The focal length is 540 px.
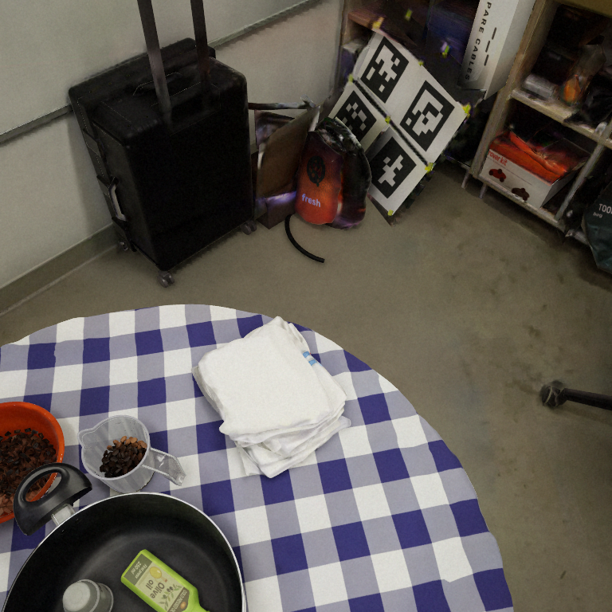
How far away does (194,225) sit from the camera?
173.4cm

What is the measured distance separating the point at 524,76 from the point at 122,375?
1.642 metres

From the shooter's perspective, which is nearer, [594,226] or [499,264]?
[594,226]

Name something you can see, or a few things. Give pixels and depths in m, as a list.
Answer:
- red bowl [30, 416]: 0.738 m
- clear measuring cup [98, 437]: 0.695 m
- shopping bag [324, 193]: 1.820 m
- black suitcase [198, 125]: 1.475 m
- green bottle [166, 590]: 0.626 m
- desk chair [555, 396]: 1.587 m

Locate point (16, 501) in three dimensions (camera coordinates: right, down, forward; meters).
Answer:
(-0.326, 0.220, 0.602)

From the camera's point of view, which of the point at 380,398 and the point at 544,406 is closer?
the point at 380,398

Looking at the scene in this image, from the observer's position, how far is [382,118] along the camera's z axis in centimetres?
203.2

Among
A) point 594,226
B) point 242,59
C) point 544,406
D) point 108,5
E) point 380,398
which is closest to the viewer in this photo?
point 380,398

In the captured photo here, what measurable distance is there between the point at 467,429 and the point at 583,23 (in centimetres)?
124.4

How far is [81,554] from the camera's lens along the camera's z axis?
661 millimetres

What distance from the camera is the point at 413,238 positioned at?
6.591 feet

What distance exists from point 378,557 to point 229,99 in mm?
1247

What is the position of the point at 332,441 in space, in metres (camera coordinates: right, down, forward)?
(0.039, 0.195, 0.773)

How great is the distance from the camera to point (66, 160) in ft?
5.235

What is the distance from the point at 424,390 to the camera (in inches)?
64.66

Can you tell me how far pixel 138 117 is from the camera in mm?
1371

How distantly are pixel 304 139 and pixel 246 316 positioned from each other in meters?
1.128

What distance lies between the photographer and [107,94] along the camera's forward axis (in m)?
1.410
